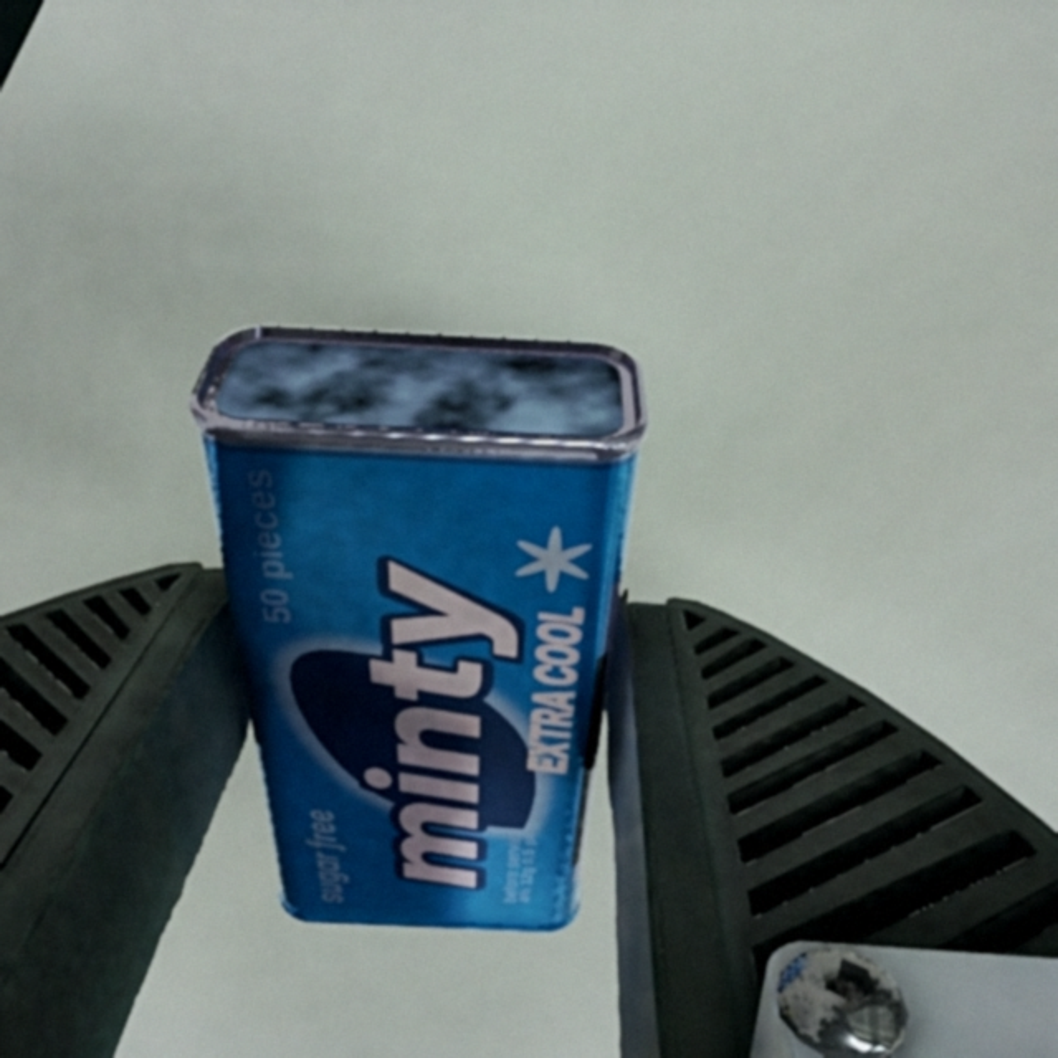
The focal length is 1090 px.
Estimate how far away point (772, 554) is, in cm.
22.3
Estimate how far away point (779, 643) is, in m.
0.112
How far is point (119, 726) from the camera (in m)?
0.093
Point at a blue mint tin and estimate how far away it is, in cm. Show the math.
Position in the image: (369, 627)
Opposite edges: (233, 620), (614, 640)
Size in the image = √((614 - 233)² + (640 - 620)²) = 382 px
True size ≈ 3.8 cm
Depth = focal length · true size / size in the image = 1090 · 3.8 / 382 = 10.8 cm
